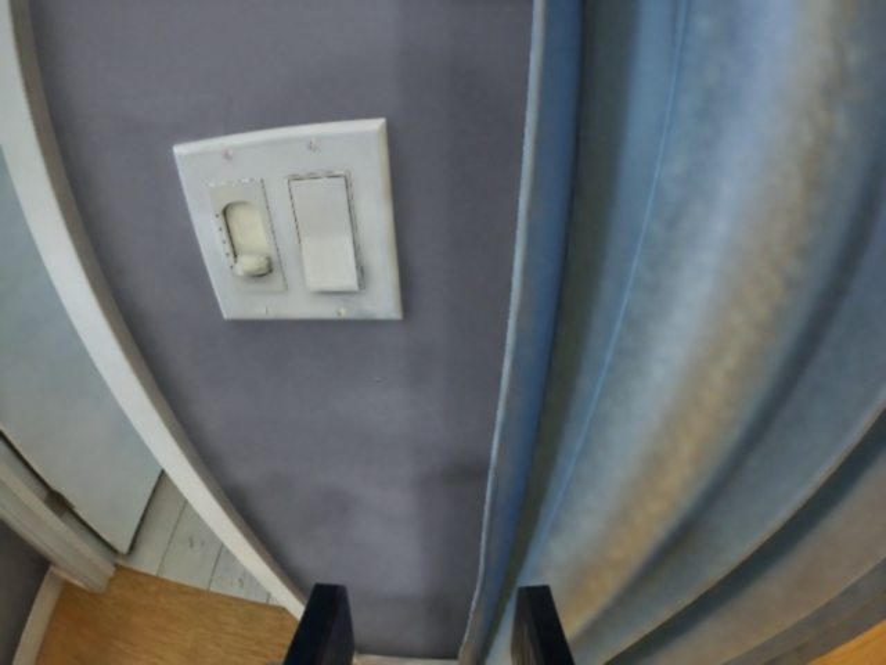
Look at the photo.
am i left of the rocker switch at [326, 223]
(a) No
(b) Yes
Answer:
a
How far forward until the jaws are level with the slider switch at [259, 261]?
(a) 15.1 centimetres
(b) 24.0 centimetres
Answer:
a
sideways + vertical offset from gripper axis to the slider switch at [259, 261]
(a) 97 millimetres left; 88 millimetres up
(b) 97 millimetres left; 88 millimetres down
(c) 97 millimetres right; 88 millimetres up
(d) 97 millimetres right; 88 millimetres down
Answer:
a
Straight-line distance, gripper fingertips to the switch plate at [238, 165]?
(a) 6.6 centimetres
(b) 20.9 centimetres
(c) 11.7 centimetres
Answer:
b
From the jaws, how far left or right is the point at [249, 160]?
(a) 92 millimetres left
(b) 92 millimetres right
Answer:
a
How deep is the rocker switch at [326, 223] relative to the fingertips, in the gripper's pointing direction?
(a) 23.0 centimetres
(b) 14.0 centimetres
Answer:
b
